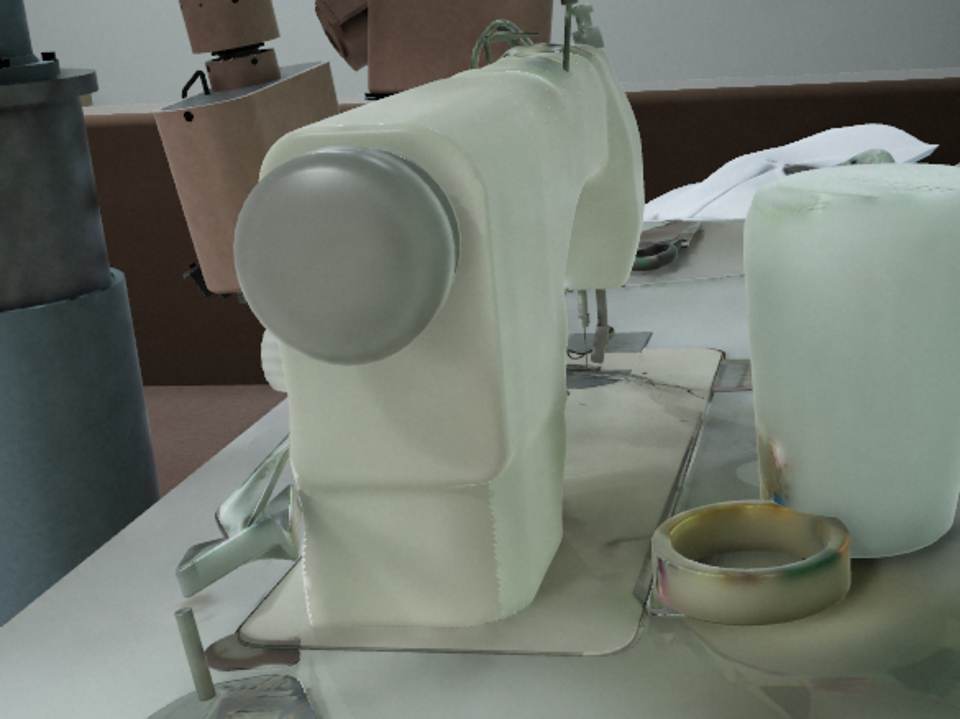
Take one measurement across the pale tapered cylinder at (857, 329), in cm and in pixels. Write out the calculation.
True size ≈ 17.2 cm
Edge pixels: (819, 515), (893, 159)
Apparent size = √((893 - 819)² + (515 - 159)²) = 364 px
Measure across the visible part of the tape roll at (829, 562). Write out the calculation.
True size ≈ 8.8 cm
Edge pixels: (653, 563), (849, 563)
Apparent size = 849 - 653 = 196 px
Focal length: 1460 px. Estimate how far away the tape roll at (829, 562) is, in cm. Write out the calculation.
Depth = focal length · true size / apparent size = 1460 · 8.8 / 196 = 65.6 cm
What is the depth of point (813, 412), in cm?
66.7
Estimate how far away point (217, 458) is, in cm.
89.5
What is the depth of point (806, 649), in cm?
61.4
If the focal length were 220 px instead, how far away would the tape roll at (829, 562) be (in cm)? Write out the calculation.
Depth = focal length · true size / apparent size = 220 · 8.8 / 196 = 9.9 cm
